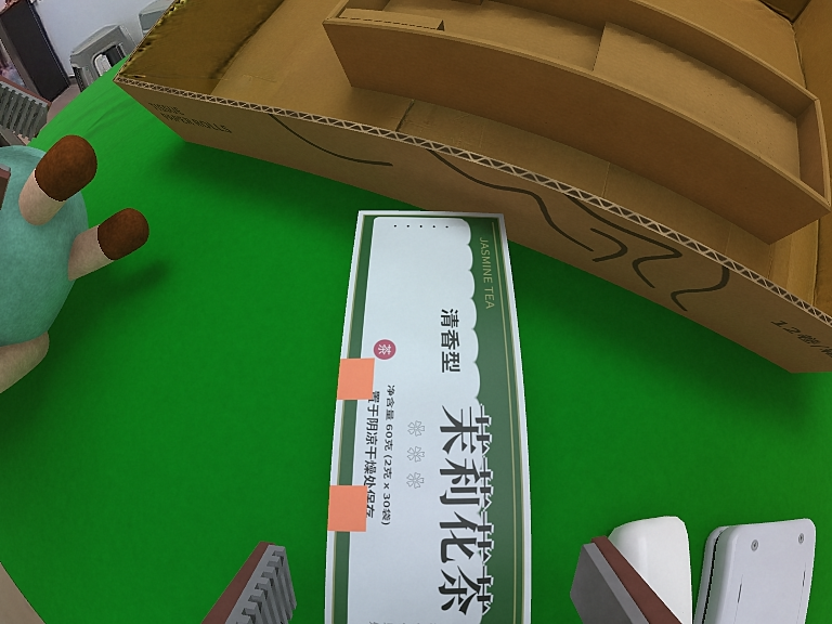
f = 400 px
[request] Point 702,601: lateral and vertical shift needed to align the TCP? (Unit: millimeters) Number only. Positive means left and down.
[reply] [-114, 57]
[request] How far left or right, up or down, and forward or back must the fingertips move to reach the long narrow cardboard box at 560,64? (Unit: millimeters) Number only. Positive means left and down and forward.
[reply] [-56, -163, 67]
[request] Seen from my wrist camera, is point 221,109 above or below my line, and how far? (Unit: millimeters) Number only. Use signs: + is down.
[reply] -157
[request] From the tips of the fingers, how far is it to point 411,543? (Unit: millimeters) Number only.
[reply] 20
